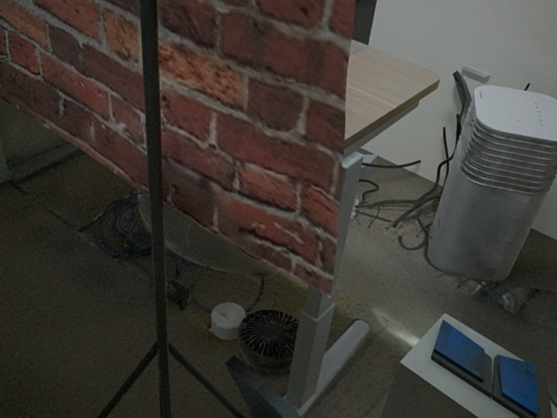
the air cleaner at pixel x=479, y=196 z distance from camera: 6 feet
camera proximity the surface at x=146, y=294 vs the surface at x=378, y=91: the surface at x=378, y=91
camera depth of the surface at x=549, y=292: 7 feet
